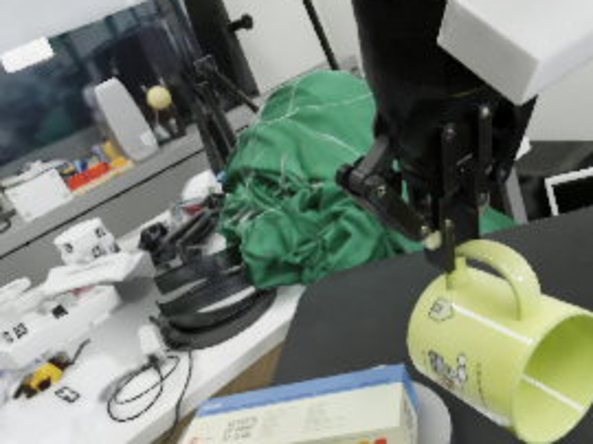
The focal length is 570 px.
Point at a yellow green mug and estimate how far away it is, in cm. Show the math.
Position in the image: (488, 348)
Edge pixels: (470, 403), (543, 294)
Size in the image = √((543 − 470)² + (403 − 294)²) = 131 px
Physical size ≈ 8.0 cm
Depth = focal length × physical size ÷ size in the image = 570 × 8.0 ÷ 131 = 34.8 cm
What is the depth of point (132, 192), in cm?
180.2
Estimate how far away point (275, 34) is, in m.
2.138
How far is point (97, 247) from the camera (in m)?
1.172
